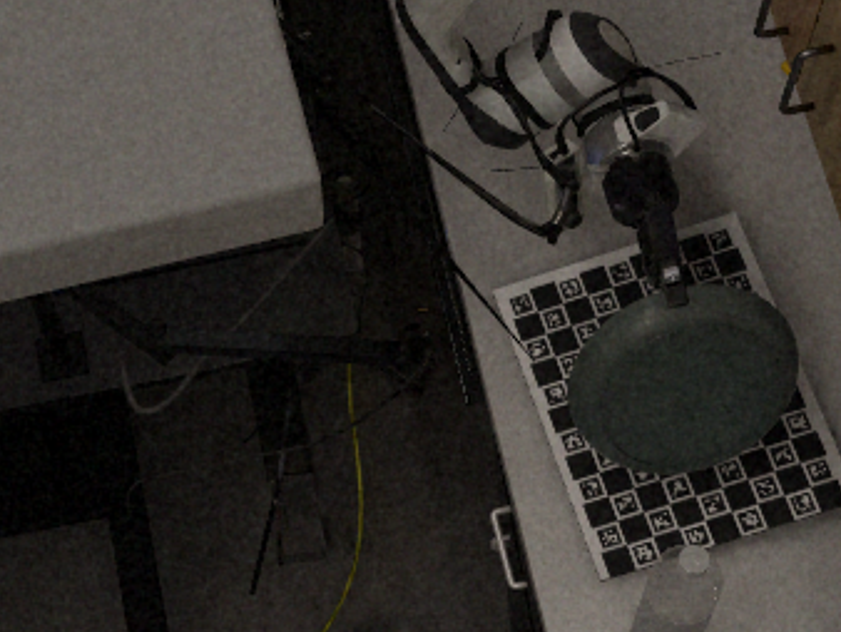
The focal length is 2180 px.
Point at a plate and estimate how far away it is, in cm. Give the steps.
Position in the image: (702, 371)
Edges: (579, 431), (790, 326)
Span in the image = √((790 − 579)² + (431 − 326)²) = 236 px
Real span ≈ 24.5 cm
Depth = focal length × real span ÷ span in the image = 2180 × 24.5 ÷ 236 = 226.3 cm
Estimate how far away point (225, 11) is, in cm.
100.6
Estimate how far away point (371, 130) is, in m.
3.660
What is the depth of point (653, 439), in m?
2.359
